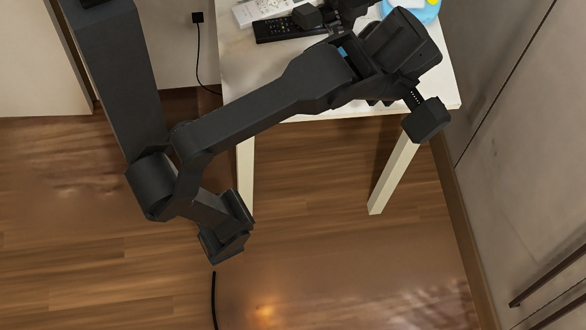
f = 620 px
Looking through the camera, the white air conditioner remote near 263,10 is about 1.31 m away.
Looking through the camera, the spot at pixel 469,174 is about 1.76 m away.
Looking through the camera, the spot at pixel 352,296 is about 1.81 m away.
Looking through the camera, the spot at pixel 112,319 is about 1.75 m away.
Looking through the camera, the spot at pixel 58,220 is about 1.86 m away.
